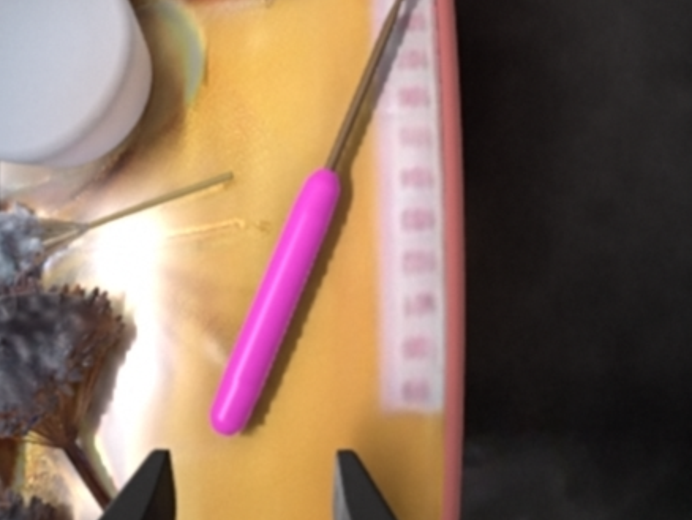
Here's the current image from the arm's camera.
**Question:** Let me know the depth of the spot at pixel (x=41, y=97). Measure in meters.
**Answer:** 0.166 m or so.

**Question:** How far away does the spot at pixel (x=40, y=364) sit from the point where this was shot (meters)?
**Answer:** That's 0.166 m.

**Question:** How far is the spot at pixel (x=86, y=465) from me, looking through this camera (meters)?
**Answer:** About 0.176 m from the camera.

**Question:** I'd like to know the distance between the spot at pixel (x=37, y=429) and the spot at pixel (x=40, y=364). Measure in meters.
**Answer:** Looks like 0.017 m.

